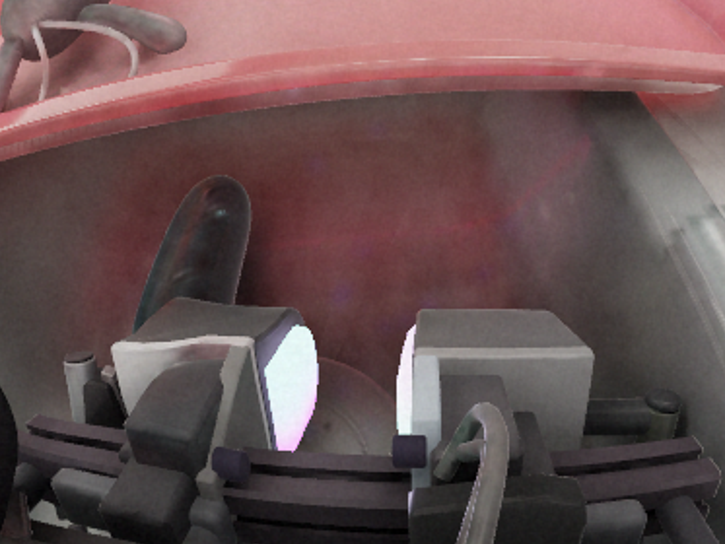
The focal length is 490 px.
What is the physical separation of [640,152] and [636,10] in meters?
0.073

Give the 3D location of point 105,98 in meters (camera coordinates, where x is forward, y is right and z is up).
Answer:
(0.070, -0.044, 0.028)

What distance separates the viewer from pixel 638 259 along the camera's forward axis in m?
0.074

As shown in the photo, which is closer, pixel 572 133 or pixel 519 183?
pixel 572 133

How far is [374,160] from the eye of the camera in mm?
176

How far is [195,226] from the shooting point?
0.127 meters

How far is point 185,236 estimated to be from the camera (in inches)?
4.90

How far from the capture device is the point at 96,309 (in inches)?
5.49

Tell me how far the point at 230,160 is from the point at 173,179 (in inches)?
0.94

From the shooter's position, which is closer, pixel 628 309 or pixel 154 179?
pixel 628 309

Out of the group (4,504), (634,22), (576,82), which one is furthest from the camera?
(634,22)

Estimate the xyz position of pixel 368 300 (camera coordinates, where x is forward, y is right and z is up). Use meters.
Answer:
(0.139, 0.002, -0.008)

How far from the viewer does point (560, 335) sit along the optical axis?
68mm

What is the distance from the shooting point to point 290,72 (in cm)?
6.9

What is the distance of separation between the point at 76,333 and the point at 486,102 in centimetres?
15.5

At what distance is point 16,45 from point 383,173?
12.7 cm

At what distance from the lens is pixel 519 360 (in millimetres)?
62

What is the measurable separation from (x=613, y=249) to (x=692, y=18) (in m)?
0.100

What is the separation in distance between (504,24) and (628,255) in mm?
67

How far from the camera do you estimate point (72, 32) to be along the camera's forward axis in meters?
0.104

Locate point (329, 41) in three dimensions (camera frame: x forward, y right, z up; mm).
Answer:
(104, -9, 53)

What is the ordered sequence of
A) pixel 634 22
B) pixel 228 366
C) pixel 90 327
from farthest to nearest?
pixel 90 327, pixel 634 22, pixel 228 366

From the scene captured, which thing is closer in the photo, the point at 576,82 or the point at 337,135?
the point at 576,82
